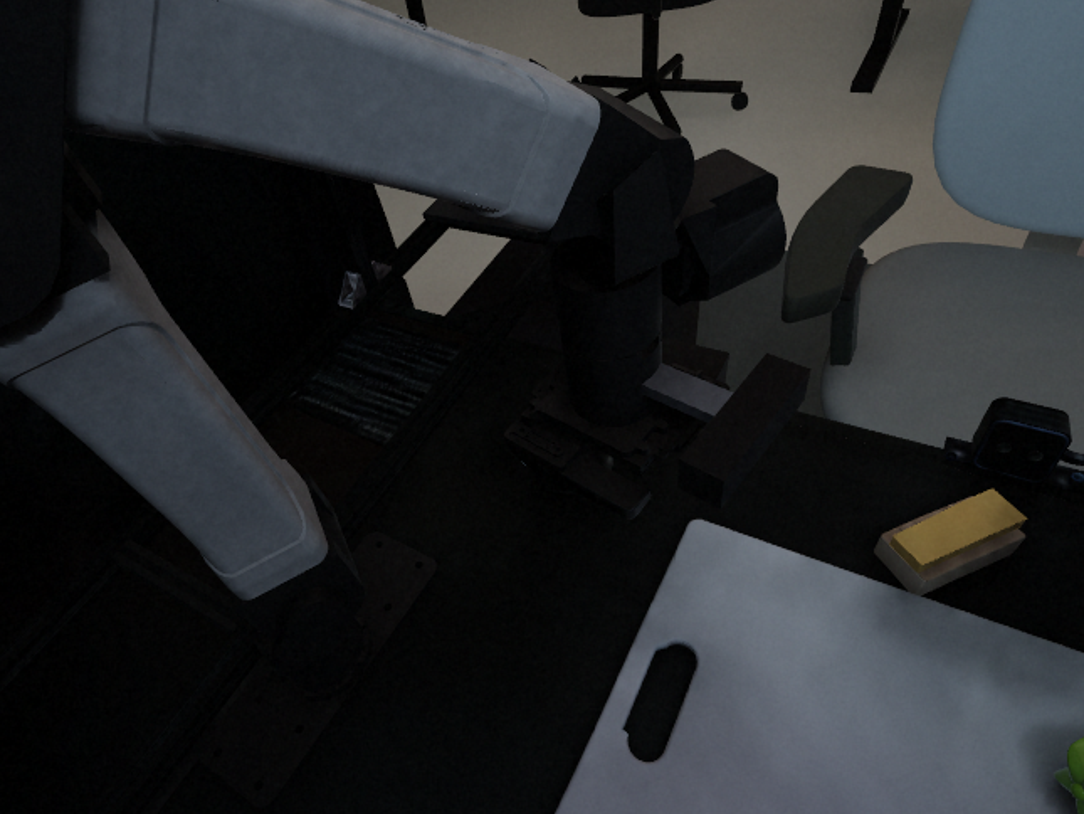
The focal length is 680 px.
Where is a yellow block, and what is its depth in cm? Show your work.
Pixel: (958, 522)
Endpoints: (900, 554), (1013, 504)
Size in the image = sqrt((1013 - 900)^2 + (554 - 504)^2) = 124 px
True size: about 8.0 cm
Depth = focal length * true size / size in the image = 680 * 8.0 / 124 = 43.9 cm
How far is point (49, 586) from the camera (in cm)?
62.1
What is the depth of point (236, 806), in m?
0.434
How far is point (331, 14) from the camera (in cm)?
21.5
